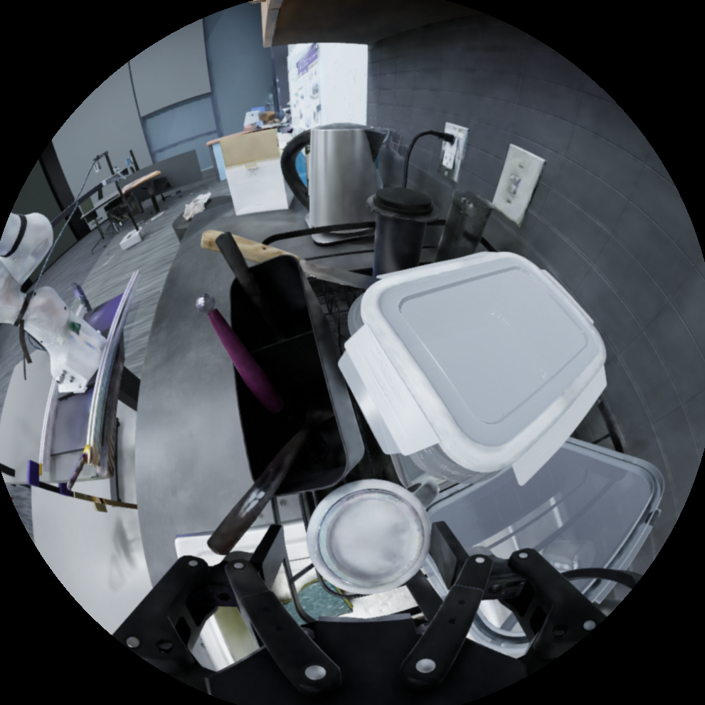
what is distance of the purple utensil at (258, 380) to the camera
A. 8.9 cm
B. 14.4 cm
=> B.
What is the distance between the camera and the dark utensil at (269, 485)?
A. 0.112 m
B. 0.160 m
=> A.
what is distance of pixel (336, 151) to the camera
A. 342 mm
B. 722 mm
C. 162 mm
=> A.
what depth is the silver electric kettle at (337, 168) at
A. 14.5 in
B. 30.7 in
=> A.
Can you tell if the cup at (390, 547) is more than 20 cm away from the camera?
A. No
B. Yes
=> A.
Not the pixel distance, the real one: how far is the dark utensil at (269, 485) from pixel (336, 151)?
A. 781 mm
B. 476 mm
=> B.
